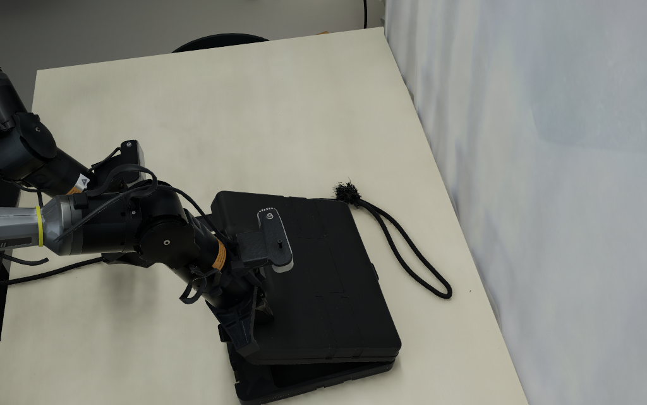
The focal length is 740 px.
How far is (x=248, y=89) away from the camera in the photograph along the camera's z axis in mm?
1408

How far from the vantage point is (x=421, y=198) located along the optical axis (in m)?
1.211

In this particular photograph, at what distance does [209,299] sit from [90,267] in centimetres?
40.7

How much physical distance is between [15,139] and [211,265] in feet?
0.990

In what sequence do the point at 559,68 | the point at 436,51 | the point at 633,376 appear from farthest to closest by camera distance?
the point at 436,51, the point at 559,68, the point at 633,376

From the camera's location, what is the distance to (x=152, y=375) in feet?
3.323

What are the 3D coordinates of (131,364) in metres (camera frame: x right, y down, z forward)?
(-0.266, 0.224, 1.025)

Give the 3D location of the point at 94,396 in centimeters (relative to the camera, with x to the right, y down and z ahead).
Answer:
(-30.8, 26.0, 99.5)

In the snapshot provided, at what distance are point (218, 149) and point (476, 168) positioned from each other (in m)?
0.475

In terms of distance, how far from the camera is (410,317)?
3.481 feet

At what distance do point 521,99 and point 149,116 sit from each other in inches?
29.89

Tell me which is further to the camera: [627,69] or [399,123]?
[399,123]

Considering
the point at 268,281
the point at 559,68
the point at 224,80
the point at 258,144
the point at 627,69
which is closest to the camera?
the point at 627,69

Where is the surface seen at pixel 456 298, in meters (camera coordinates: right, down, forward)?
(0.194, 0.140, 1.080)

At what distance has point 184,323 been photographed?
1.066 metres

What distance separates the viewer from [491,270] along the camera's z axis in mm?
1062

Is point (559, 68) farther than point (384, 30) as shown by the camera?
No

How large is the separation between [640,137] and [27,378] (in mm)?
836

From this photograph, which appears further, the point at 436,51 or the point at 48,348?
the point at 436,51

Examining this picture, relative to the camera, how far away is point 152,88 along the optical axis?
4.652 feet

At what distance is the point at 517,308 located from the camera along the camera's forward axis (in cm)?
96.5

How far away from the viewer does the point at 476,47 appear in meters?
0.975

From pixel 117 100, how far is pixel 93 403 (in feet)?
2.042
